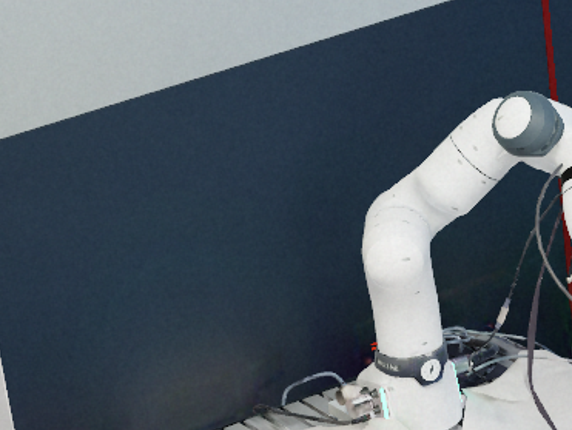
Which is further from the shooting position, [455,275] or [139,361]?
[455,275]

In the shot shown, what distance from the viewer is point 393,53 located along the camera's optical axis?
433.4cm

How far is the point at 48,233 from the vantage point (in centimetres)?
406.6

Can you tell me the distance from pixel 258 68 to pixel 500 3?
511 millimetres

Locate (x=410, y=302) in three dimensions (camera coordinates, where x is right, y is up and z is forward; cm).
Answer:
(20.5, -14.4, 401.6)

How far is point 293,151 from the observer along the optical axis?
4.276 meters

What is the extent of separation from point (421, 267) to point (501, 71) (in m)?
0.651

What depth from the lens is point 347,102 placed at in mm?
4309

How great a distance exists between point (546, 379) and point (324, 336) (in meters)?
0.410

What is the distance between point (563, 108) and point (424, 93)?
569 mm

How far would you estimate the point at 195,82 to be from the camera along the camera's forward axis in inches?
162.99

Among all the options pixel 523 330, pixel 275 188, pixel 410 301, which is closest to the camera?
pixel 410 301

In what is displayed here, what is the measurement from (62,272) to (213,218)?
0.294 m

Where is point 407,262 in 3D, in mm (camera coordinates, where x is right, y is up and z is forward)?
(196, -77, 3927)

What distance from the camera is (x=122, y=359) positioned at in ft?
13.776

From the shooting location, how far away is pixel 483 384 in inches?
170.17

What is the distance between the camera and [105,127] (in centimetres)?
407.3

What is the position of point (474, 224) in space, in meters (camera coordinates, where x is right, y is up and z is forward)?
(0.348, -0.017, 4.518)

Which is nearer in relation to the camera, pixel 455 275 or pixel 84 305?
pixel 84 305

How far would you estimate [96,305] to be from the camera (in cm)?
414.6

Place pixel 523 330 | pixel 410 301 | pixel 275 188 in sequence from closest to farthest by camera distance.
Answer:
pixel 410 301 → pixel 275 188 → pixel 523 330

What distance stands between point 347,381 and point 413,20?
2.166 ft

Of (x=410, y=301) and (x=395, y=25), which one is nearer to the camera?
(x=410, y=301)
